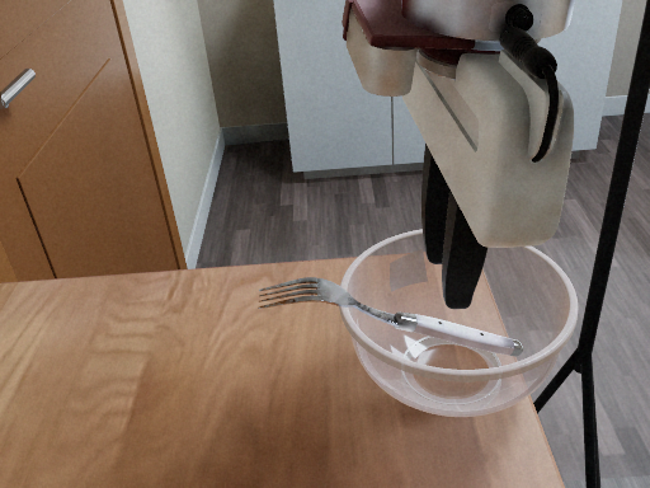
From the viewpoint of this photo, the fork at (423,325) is 45 cm away.
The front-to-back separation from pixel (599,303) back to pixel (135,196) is 66 cm.
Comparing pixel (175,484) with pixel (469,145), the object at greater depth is pixel (175,484).
